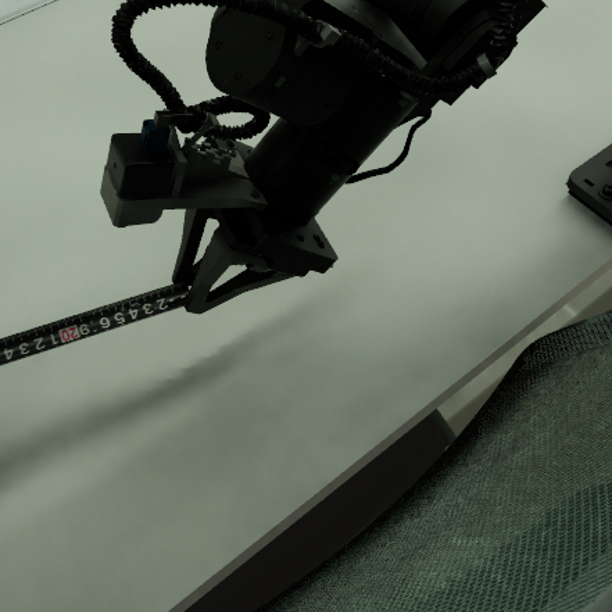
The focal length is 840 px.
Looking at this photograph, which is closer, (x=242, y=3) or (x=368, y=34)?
(x=242, y=3)

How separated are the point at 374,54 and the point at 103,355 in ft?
1.046

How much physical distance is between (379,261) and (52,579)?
0.338 metres

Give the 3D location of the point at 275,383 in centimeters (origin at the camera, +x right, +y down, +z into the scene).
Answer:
(-2.2, 5.7, 61.4)

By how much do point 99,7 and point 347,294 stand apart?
42.7cm

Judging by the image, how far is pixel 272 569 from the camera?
2.600ft

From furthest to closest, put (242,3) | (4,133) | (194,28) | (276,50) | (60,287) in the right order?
(194,28) → (4,133) → (60,287) → (276,50) → (242,3)

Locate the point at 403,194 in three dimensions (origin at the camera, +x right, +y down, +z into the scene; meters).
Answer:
(0.084, -0.096, 0.720)

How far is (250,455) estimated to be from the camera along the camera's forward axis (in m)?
0.582

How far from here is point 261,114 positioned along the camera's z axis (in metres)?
0.486

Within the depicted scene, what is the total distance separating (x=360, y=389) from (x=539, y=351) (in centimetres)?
18.3

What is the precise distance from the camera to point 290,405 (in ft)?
1.983

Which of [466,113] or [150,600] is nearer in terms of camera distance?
[150,600]

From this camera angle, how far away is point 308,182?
49.4 cm

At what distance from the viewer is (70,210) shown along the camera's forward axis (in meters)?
0.695

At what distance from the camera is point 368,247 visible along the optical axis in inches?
27.04

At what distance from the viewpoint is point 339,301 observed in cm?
65.6

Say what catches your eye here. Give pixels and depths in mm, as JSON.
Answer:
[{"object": "chair", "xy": [590, 578], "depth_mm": 338}]
